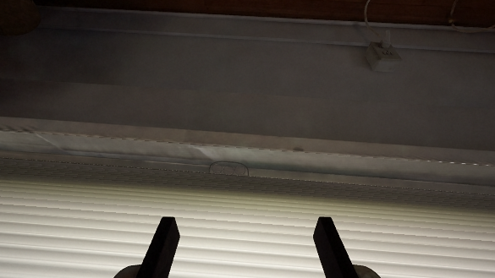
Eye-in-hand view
Operator check: the spot at column 299, row 146 left or right of TCP? -> Right
Measure how far the spot at column 5, row 133 is from the gripper's fingertips. -> 37.5 centimetres
sideways move needed to align with the spot at column 211, row 177? -> 4.5 centimetres to the left
For this image, determine the depth of the spot at column 211, row 177. -> 26.3 centimetres
From where this photo was taken, how far away is the spot at column 299, row 146? -> 26.1 centimetres
